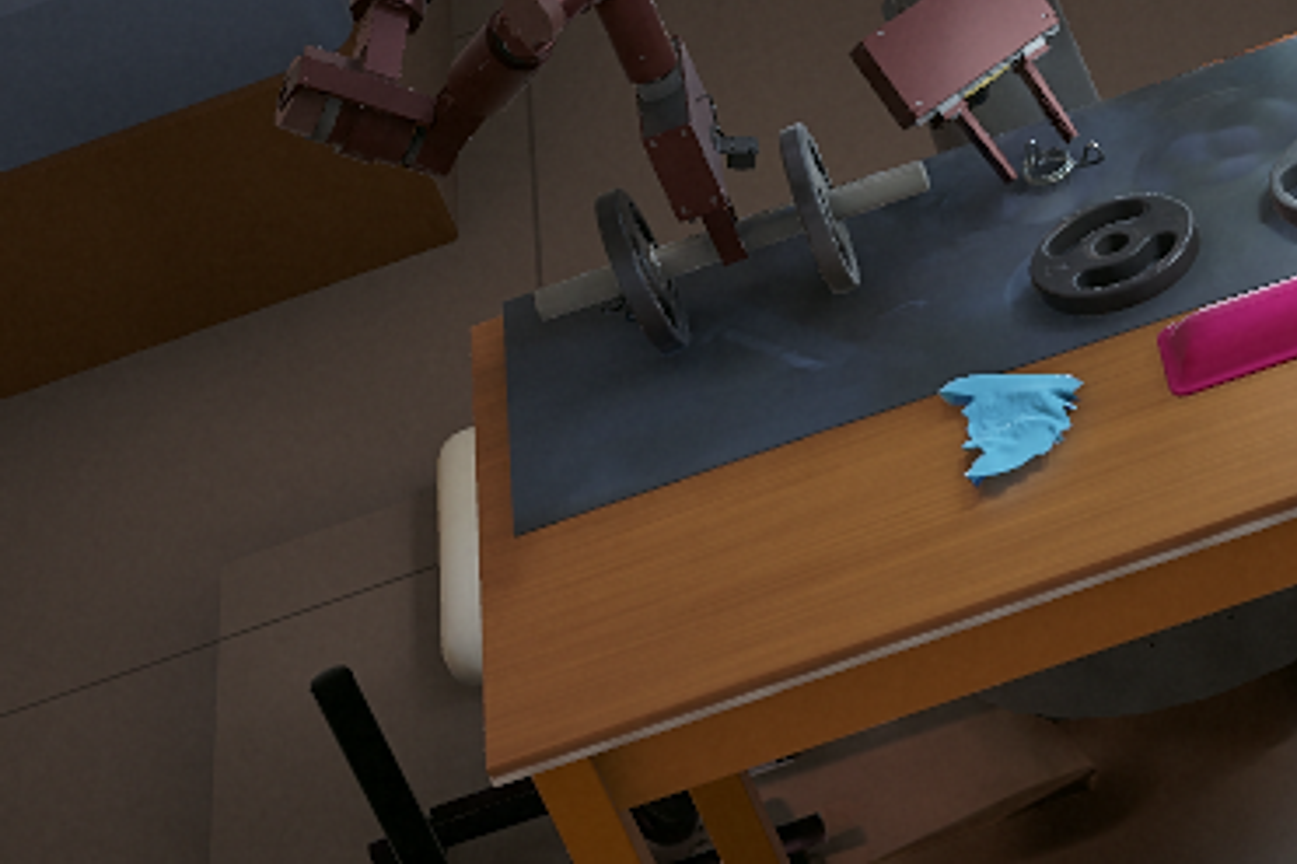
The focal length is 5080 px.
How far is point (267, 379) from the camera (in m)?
6.068
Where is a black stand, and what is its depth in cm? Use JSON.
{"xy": [351, 722], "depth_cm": 490.2}
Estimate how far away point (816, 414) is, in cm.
419.4
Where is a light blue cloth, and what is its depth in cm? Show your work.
Pixel: (1005, 404)
Opposite edges: (969, 433), (1076, 396)
Apparent size = √((1076 - 969)² + (433 - 396)²) = 113 px
Real size ≈ 9.1 cm
Depth = focal length × real size / apparent size = 5080 × 9.1 / 113 = 409.1 cm
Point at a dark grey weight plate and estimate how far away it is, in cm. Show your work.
Pixel: (1127, 229)
Opposite edges: (1031, 283), (1199, 227)
Apparent size = √((1199 - 1031)² + (283 - 227)²) = 177 px
Real size ≈ 14.6 cm
Depth = focal length × real size / apparent size = 5080 × 14.6 / 177 = 419.0 cm
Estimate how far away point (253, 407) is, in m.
6.026
